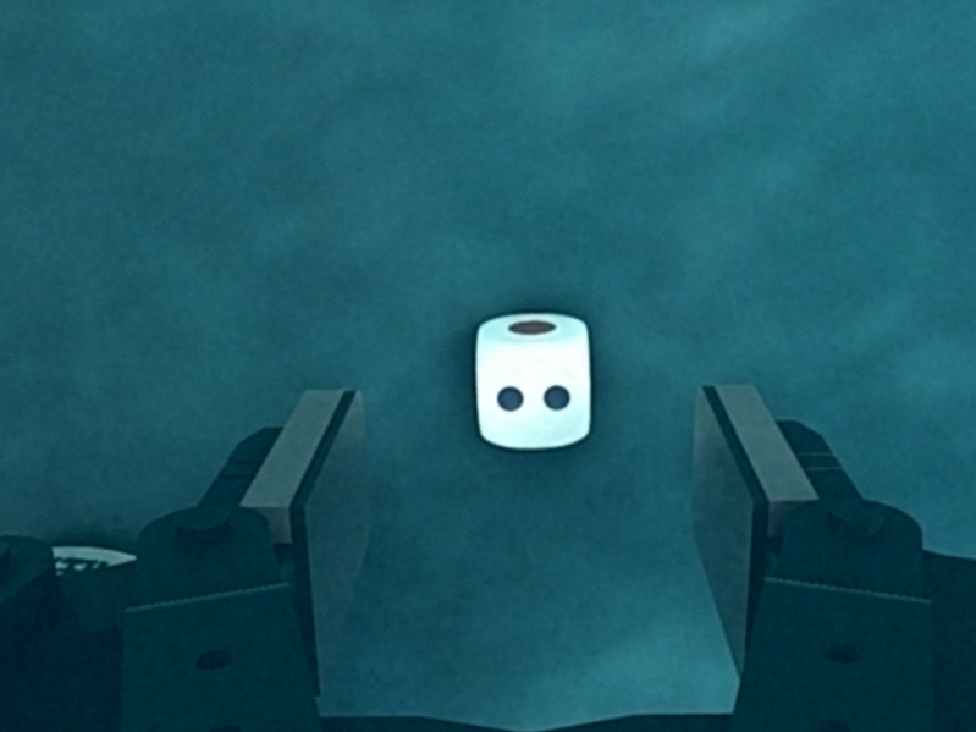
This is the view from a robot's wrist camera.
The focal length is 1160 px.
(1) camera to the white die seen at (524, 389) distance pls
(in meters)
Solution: I'd estimate 0.177 meters.
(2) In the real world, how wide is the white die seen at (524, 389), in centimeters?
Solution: Roughly 1.7 centimeters.
